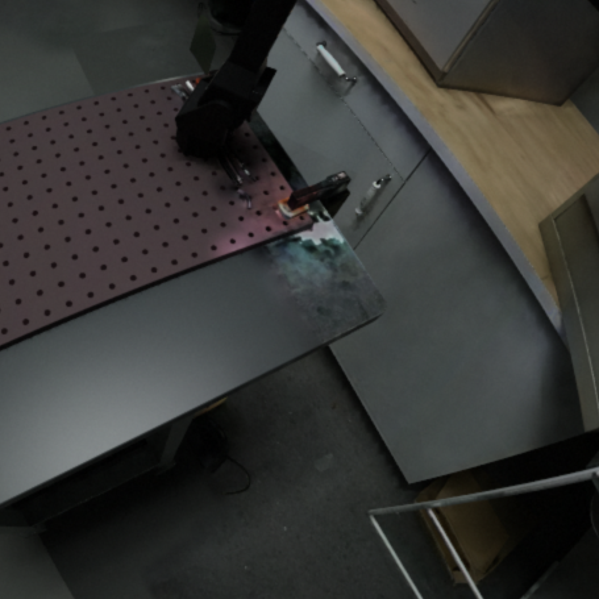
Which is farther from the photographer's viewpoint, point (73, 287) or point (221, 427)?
point (221, 427)

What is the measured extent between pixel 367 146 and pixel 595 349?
0.629 meters

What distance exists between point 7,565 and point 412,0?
1655mm

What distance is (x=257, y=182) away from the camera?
607 mm

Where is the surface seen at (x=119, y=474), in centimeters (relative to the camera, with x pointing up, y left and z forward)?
(-41.1, 43.2, 106.8)

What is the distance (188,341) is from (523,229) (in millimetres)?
607

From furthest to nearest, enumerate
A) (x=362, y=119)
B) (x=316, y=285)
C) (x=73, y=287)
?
(x=362, y=119)
(x=316, y=285)
(x=73, y=287)

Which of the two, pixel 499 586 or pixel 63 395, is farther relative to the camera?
pixel 499 586

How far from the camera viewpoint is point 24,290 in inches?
17.85

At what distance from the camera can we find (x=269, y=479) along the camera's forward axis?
133.8 centimetres

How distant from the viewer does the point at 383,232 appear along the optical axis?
108.6 cm

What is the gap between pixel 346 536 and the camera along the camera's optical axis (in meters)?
1.326

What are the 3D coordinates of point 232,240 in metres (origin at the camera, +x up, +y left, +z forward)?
(0.068, 0.077, 0.558)

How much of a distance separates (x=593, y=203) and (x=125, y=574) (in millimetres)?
1340

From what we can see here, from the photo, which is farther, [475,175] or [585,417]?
[475,175]

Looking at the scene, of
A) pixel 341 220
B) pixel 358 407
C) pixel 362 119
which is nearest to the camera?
pixel 362 119

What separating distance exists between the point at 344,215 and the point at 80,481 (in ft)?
2.946

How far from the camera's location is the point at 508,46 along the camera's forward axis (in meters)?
0.838

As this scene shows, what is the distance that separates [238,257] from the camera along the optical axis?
1.857 feet

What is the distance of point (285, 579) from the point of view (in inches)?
47.91

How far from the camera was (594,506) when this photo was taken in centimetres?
74.9

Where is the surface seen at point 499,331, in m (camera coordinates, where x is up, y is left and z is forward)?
(-0.058, -0.383, 0.891)

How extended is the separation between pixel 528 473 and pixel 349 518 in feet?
2.458
